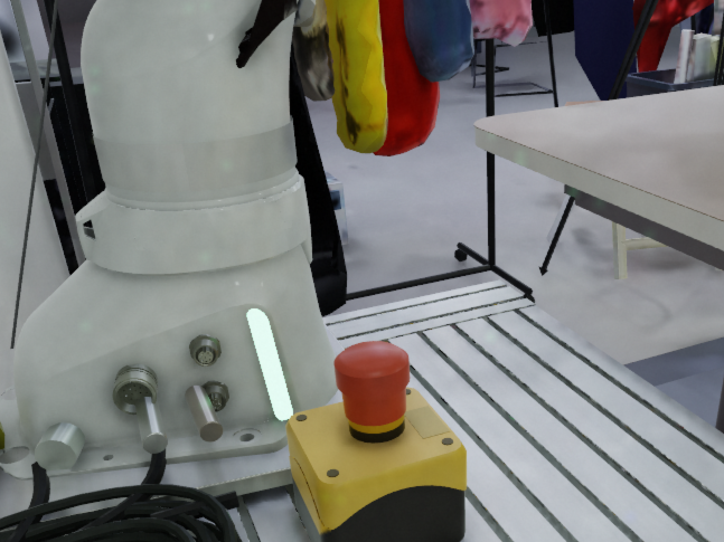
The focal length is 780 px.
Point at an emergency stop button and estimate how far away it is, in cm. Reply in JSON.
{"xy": [364, 459], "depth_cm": 38.0}
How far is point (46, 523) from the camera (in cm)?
39.6
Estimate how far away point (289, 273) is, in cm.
46.8
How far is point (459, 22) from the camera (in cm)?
179.3
